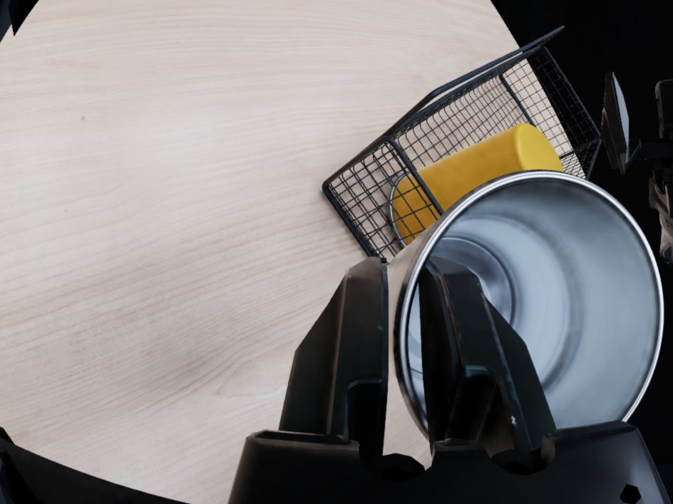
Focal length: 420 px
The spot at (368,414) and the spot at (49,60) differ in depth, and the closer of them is the spot at (368,414).
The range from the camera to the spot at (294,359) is 7.1 centimetres.
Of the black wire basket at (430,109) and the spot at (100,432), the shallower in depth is the spot at (100,432).
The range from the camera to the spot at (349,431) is 6.3 centimetres.
